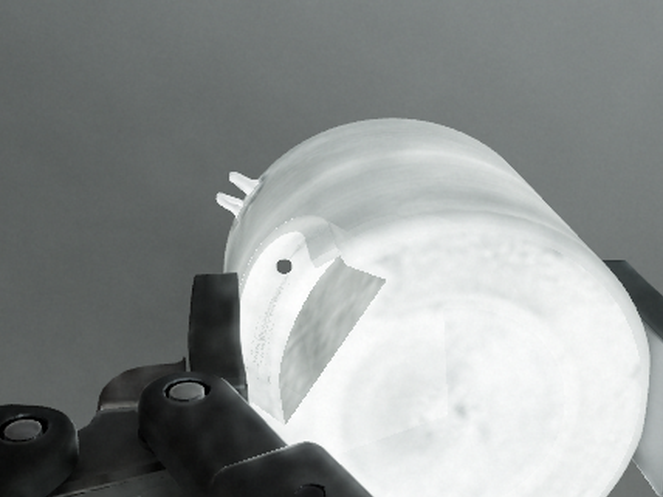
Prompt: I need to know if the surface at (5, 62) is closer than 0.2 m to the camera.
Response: no

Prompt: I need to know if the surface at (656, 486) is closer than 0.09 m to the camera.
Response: no

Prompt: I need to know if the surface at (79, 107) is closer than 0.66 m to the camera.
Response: yes

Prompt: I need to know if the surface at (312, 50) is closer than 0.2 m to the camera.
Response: no

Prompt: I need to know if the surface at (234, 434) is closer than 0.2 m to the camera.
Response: yes

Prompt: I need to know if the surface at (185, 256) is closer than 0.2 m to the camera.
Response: no

